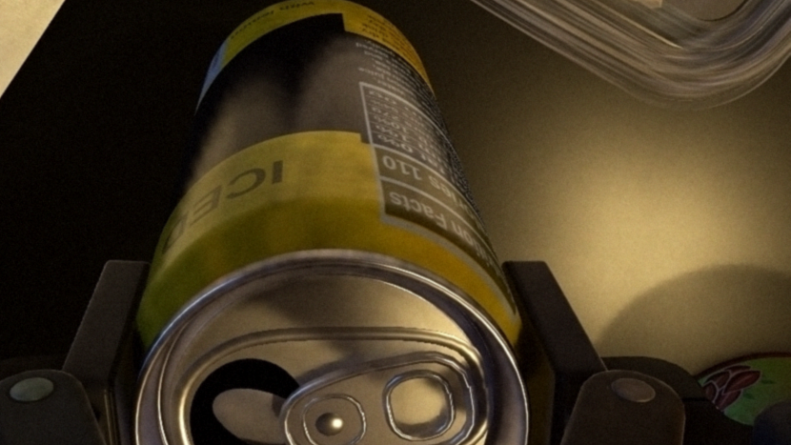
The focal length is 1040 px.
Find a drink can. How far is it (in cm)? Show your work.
Position in the image: (310, 154)
Endpoints: (156, 246), (492, 246)
Size in pixels = 492 − 156 = 336 px
Actual size ≈ 4.8 cm
Depth = focal length × actual size / size in pixels = 1040 × 4.8 / 336 = 14.9 cm
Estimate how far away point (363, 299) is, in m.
0.133
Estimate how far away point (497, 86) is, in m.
0.334
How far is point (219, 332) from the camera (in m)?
0.135
